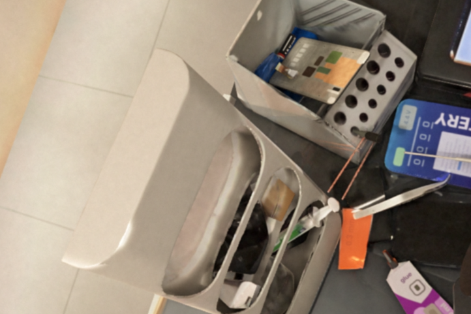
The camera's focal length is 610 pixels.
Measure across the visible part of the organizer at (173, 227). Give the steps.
Real size ~ 18.0 cm
Opposite edges: (178, 301), (255, 126)
Size in the image = sqrt((255 - 178)**2 + (301 - 126)**2) = 191 px
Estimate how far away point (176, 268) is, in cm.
59.1
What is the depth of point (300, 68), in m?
0.745
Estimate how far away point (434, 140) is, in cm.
73.8
